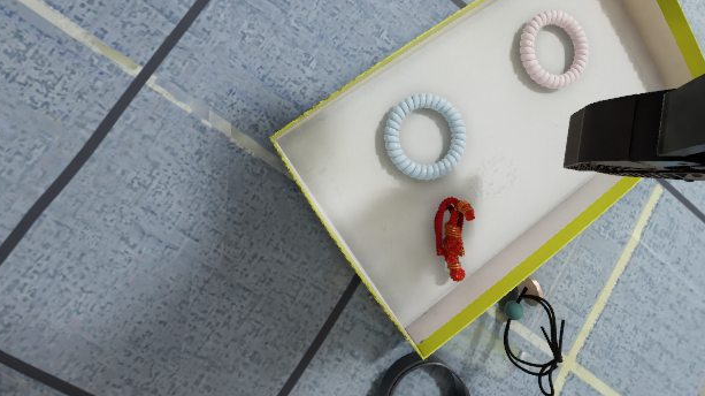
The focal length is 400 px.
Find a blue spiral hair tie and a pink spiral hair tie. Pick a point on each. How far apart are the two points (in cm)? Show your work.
Blue spiral hair tie: at (444, 108), depth ≈ 26.1 cm
Pink spiral hair tie: at (526, 38), depth ≈ 27.8 cm
Difference in the image plane ≈ 7.9 cm
Depth difference = 27.8 − 26.1 = 1.7 cm
Straight-line distance = √(difference in the image plane² + depth difference²) = √(7.9² + 1.7²) = 8.1 cm
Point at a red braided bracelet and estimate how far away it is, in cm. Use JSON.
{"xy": [454, 236], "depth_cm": 25.7}
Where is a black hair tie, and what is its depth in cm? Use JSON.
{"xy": [533, 294], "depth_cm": 27.0}
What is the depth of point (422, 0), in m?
0.269
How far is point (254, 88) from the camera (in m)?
0.241
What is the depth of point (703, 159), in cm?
14.4
